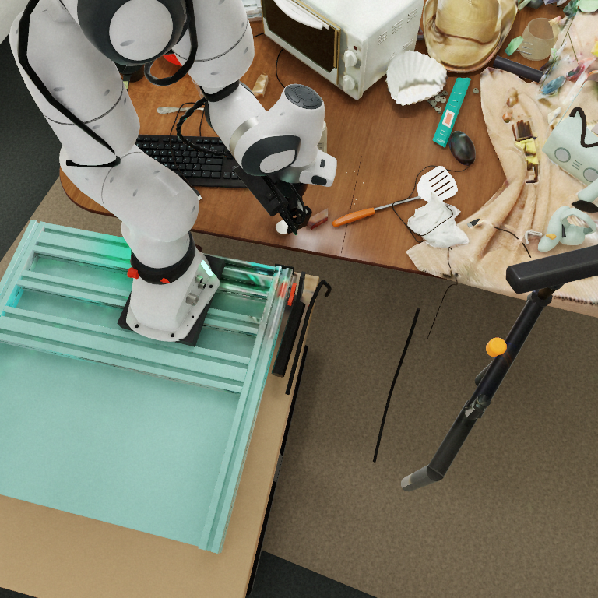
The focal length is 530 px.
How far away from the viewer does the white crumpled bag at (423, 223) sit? The camera is 1.20 m from the white crumpled bag at (423, 223).
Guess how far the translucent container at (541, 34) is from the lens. 1.43 m.
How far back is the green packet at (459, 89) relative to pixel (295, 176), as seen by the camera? I'd say 0.35 m.
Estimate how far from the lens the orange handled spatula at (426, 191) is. It's roughly 1.26 m from the lens.
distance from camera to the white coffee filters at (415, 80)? It's roughly 1.40 m from the lens.
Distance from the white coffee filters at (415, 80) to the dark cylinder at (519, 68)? Roughly 0.27 m.
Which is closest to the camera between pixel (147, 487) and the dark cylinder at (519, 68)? Pixel (147, 487).
